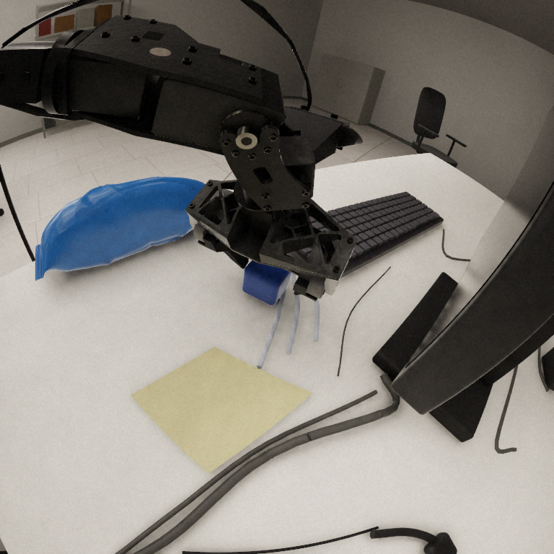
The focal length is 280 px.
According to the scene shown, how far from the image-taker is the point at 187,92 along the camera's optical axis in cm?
9.8

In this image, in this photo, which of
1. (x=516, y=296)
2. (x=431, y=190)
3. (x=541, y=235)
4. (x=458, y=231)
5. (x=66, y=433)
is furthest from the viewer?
(x=431, y=190)

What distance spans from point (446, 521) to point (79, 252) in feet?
1.66

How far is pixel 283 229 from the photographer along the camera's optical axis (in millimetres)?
227

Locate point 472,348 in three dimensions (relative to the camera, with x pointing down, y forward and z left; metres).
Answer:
(0.047, 0.150, -0.129)

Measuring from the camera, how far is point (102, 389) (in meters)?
0.22

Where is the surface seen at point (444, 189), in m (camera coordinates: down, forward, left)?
(-0.300, 0.811, -0.574)

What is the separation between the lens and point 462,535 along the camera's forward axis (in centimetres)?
15.5

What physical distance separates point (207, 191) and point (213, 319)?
0.14 metres

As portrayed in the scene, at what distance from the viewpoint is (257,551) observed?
14.6 centimetres

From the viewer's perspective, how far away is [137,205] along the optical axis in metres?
0.30

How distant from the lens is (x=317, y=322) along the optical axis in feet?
1.06

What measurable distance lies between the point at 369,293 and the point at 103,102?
0.37 metres

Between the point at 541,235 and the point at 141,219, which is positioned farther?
the point at 141,219

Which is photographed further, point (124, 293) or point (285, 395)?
point (124, 293)

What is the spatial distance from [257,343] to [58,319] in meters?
0.24

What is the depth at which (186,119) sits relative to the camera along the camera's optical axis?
0.364 ft
